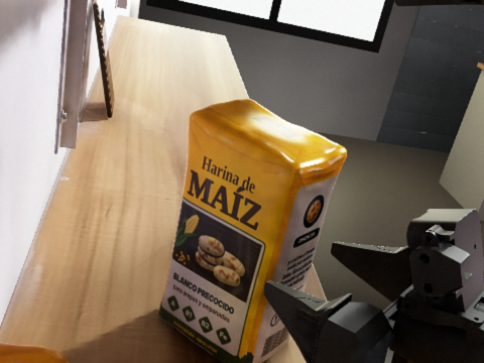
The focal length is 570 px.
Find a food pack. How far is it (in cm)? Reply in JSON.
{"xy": [287, 169], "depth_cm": 38.7}
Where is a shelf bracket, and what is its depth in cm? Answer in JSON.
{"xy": [67, 122], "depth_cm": 63.6}
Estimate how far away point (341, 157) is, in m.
0.433
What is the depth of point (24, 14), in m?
0.395
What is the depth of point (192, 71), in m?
1.204
